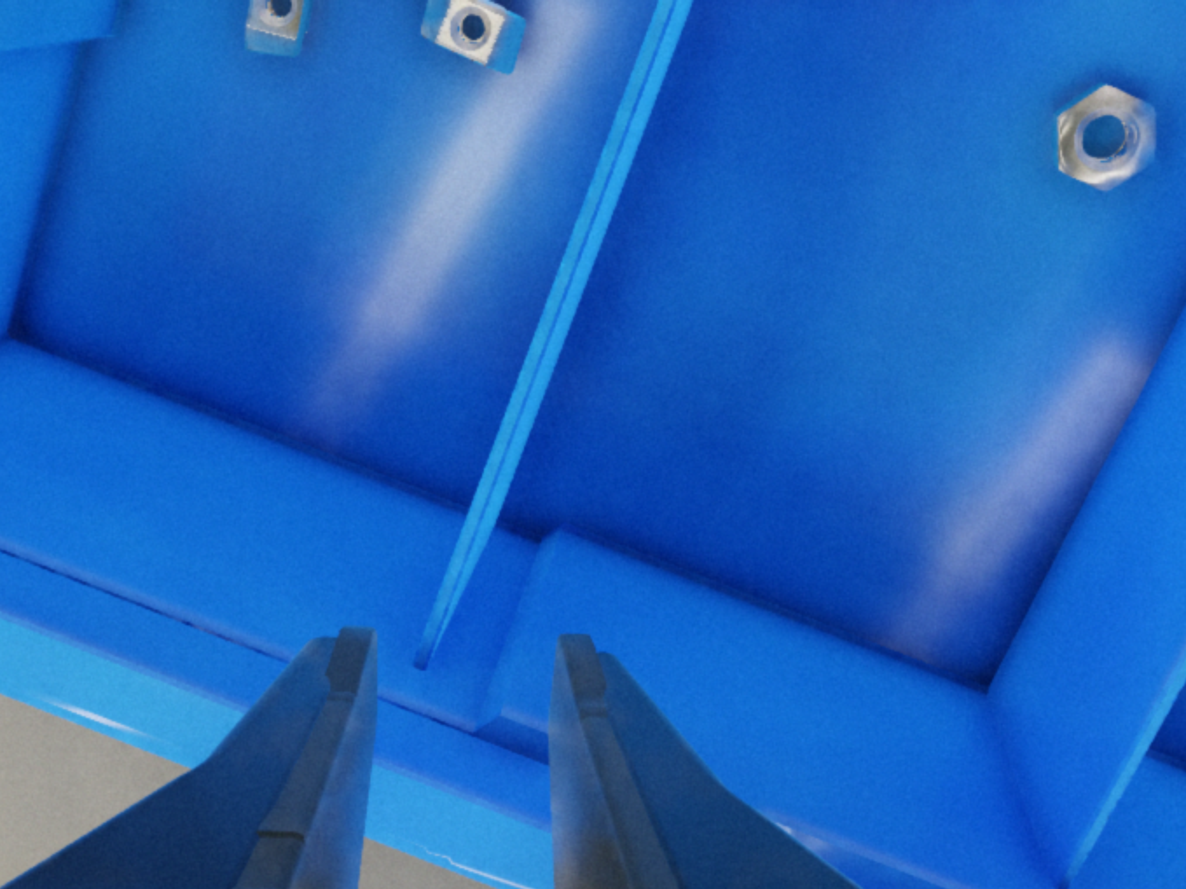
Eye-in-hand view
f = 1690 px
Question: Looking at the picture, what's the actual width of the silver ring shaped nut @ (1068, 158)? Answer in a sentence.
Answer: A gripper closing on the silver ring shaped nut @ (1068, 158) needs an opening of about 15 millimeters.

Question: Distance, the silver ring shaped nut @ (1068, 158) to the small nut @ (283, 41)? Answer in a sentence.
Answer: The real-world distance between the silver ring shaped nut @ (1068, 158) and the small nut @ (283, 41) is approximately 109 millimeters.

